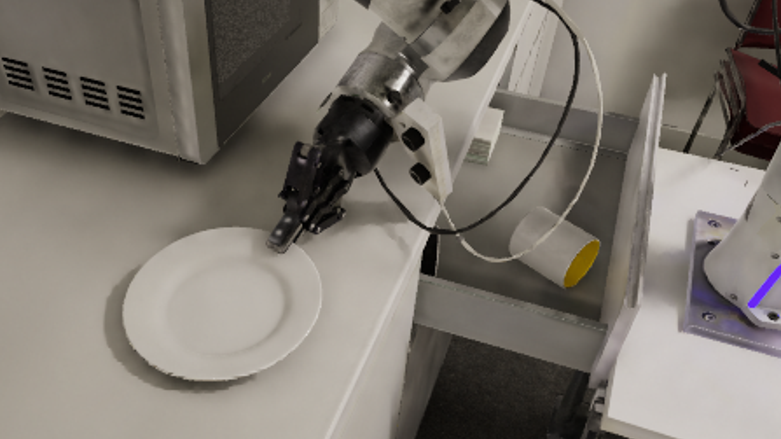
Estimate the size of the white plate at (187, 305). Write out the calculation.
Physical span ≈ 18.8 cm
Edges: (122, 304), (321, 304)
Span in pixels = 321 − 122 = 199 px
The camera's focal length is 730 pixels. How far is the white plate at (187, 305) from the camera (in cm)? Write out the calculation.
Depth = focal length × physical span / span in pixels = 730 × 18.8 / 199 = 69.0 cm
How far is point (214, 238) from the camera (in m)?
0.75
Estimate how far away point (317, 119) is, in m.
0.97
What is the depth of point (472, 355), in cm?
188.9
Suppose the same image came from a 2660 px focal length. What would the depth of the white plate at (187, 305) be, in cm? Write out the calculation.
Depth = focal length × physical span / span in pixels = 2660 × 18.8 / 199 = 251.3 cm
